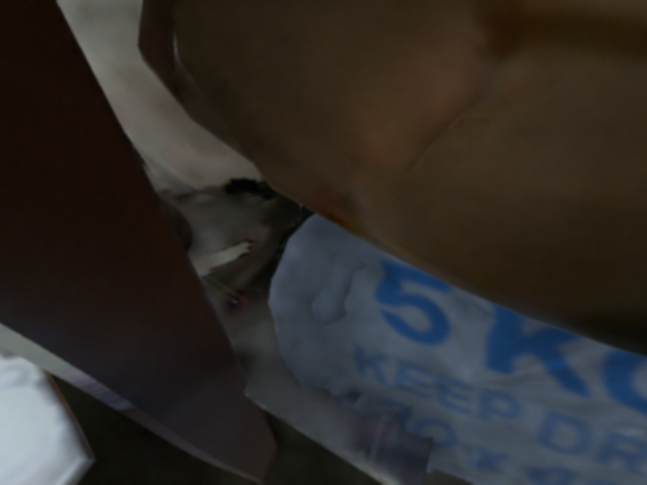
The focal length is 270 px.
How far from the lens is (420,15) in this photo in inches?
1.67

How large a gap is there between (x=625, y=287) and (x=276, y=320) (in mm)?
124

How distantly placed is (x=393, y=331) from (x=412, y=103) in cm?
9.0

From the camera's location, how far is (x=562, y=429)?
0.353ft

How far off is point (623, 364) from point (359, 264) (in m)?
0.092

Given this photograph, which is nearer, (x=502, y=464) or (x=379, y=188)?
(x=379, y=188)

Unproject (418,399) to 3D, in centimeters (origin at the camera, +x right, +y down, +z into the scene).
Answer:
(4.4, 7.3, 12.6)

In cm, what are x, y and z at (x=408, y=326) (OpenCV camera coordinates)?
(3.4, 3.4, 11.0)

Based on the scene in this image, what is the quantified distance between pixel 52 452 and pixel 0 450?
0.041 feet

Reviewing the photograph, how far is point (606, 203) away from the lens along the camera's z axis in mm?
40

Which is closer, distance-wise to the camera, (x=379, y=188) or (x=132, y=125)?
(x=379, y=188)

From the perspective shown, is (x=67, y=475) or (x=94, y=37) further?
(x=94, y=37)

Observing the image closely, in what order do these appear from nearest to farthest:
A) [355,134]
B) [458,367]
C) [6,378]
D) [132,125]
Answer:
1. [355,134]
2. [6,378]
3. [458,367]
4. [132,125]

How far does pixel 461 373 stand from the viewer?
10.8 centimetres

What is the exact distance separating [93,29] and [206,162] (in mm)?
92

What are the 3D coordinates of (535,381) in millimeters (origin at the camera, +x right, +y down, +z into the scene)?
(81, 53, 104)

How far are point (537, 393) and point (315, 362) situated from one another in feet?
0.303

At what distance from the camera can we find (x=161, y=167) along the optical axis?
0.248m

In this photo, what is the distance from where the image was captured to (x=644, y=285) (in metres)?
0.044

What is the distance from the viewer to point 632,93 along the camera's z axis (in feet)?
0.134

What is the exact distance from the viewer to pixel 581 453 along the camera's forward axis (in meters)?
0.109

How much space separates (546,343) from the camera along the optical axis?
89 millimetres

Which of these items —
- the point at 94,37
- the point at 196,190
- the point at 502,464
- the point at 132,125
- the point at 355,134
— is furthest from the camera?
the point at 196,190
